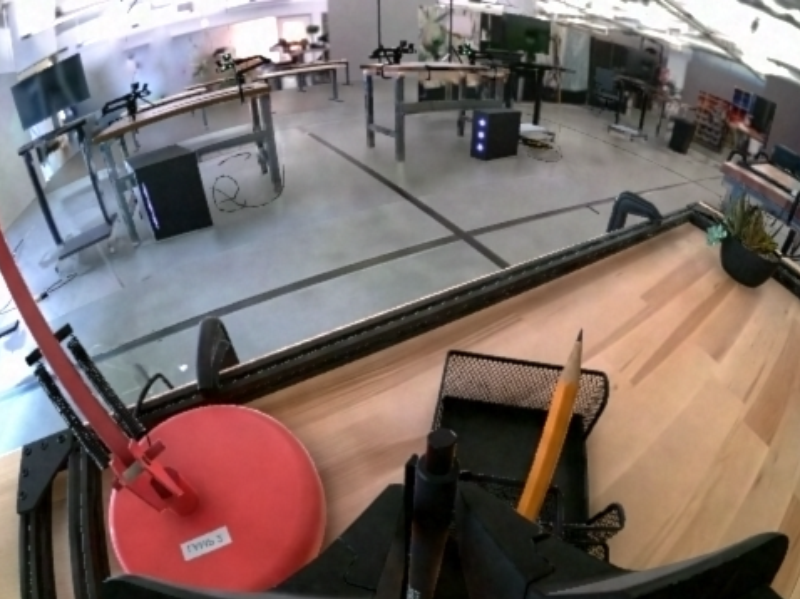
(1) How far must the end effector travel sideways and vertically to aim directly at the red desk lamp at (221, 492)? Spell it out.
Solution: one hundred four millimetres left; fifty-six millimetres down
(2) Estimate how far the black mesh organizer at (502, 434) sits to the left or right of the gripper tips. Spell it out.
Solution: sixty-two millimetres right
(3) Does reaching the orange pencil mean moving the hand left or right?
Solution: right
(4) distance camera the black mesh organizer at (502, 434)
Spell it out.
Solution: two hundred thirty-seven millimetres
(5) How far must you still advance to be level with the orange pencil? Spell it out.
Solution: ten millimetres
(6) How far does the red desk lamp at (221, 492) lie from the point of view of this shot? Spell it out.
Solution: one hundred eighty millimetres
